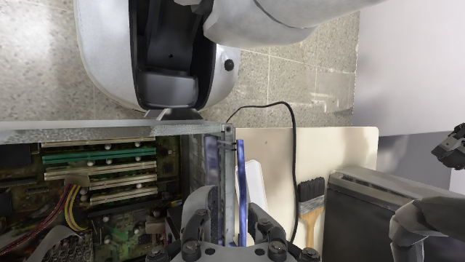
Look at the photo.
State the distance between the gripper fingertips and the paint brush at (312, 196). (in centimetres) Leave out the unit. 42.5
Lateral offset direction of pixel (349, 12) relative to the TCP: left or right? right
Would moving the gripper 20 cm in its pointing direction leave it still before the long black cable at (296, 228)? yes
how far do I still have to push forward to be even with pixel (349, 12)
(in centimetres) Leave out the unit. 6.4
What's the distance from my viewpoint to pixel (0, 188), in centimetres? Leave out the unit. 23.2
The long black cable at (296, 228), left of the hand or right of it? right
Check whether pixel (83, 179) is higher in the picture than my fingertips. yes
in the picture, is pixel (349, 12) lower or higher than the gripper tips higher
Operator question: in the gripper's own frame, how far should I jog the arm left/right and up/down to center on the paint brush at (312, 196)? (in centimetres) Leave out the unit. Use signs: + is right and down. (21.7, 13.8)
